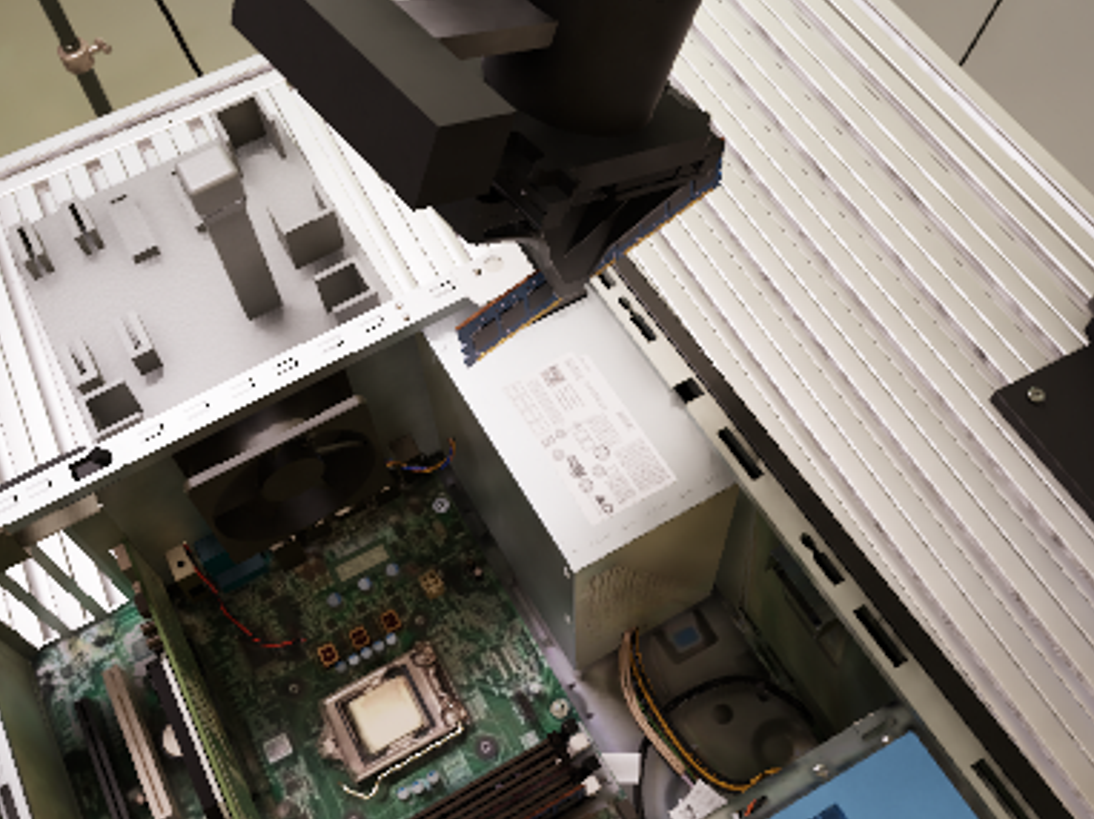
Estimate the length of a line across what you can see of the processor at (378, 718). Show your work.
Physical size ≈ 3.7 cm
Opposite edges: (352, 733), (417, 699)
Apparent size = √((417 - 352)² + (733 - 699)²) = 73 px
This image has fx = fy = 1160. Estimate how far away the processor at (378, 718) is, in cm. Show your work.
Depth = focal length × physical size / apparent size = 1160 × 3.7 / 73 = 58.8 cm
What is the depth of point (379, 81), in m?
0.282
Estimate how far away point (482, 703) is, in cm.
60.0
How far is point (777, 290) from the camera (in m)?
0.738
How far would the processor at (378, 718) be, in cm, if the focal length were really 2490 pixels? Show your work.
Depth = focal length × physical size / apparent size = 2490 × 3.7 / 73 = 126.2 cm
